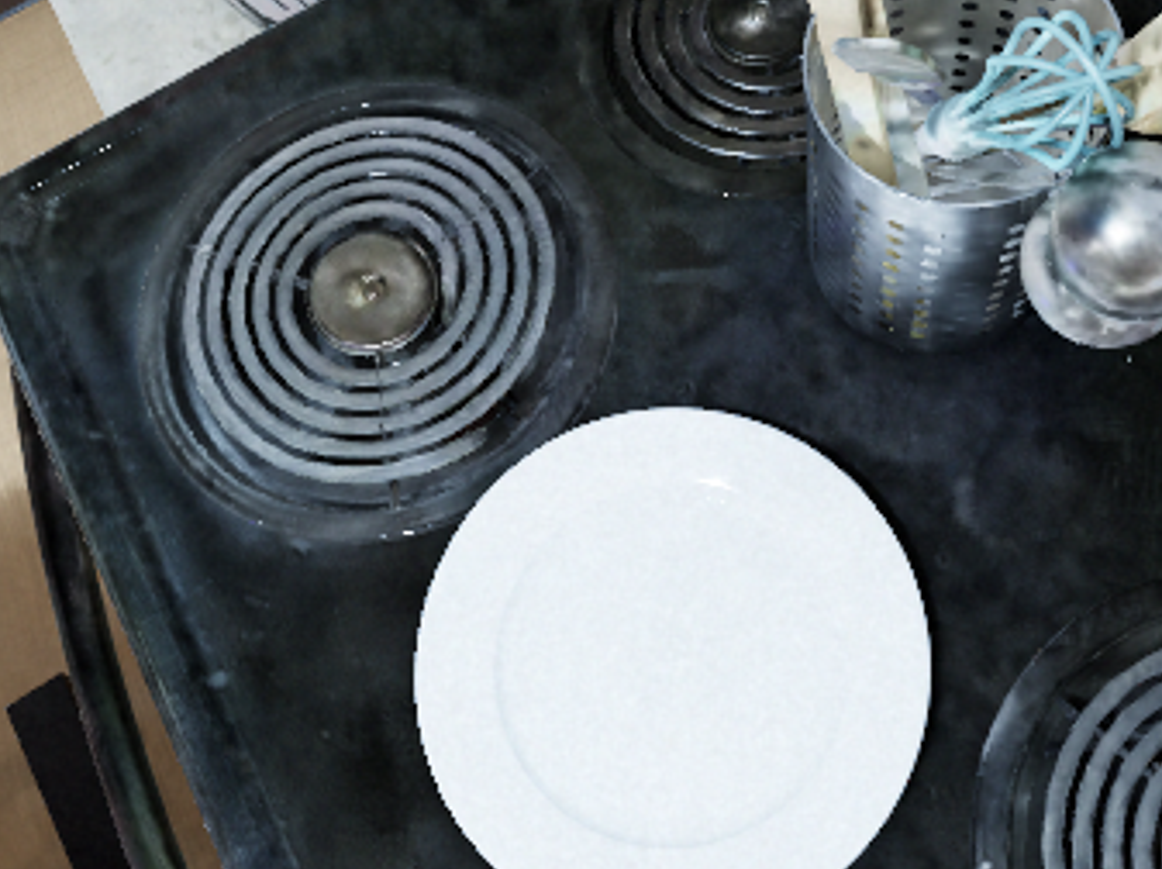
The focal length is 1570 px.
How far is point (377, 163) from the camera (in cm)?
79.3
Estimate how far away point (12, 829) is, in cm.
161.8
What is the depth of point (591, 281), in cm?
76.5
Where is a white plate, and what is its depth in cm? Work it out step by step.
Position in the image: (712, 705)
Opposite edges: (486, 858), (858, 486)
Apparent size = √((858 - 486)² + (858 - 486)²) = 526 px
Real size ≈ 22.4 cm
Depth = focal length · real size / apparent size = 1570 · 22.4 / 526 = 66.9 cm
